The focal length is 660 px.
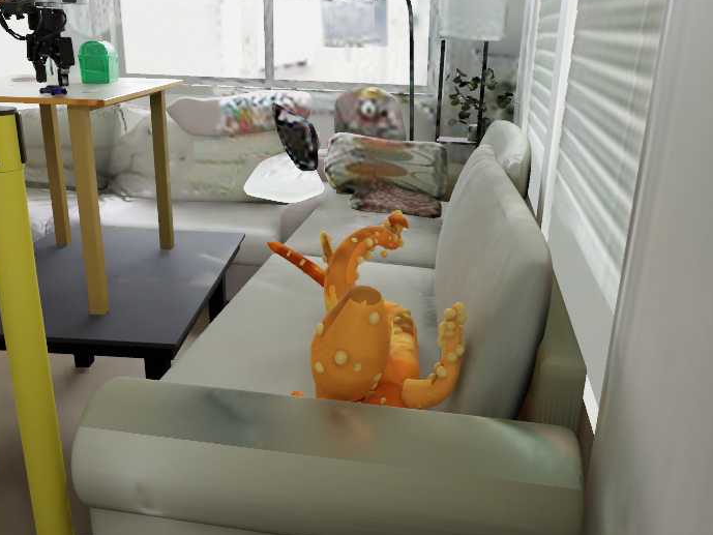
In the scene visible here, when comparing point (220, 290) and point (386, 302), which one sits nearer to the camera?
point (386, 302)

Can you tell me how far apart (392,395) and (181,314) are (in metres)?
0.676

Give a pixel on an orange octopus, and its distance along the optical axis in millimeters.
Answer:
(367, 329), 1068 millimeters

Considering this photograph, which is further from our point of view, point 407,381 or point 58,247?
point 58,247

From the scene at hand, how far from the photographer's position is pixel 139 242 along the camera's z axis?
7.080 ft

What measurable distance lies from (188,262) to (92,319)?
0.443 m

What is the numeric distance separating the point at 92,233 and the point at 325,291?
1.993ft

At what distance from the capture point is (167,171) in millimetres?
2021

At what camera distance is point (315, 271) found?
1656 millimetres

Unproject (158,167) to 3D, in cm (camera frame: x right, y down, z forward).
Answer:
(-60.1, -30.5, 200.9)

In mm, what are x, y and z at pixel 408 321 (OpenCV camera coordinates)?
(120, 125, 1543)

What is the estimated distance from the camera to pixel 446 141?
3.013 m

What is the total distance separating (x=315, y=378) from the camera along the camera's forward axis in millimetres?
1164

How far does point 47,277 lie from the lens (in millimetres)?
1841

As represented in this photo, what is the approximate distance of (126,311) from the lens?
164.2cm

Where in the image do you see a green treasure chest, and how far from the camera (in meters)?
[95, 58], 1.737 meters

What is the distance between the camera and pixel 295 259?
1657 millimetres

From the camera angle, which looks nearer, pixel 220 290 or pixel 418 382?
pixel 418 382

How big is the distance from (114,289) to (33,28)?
680 mm
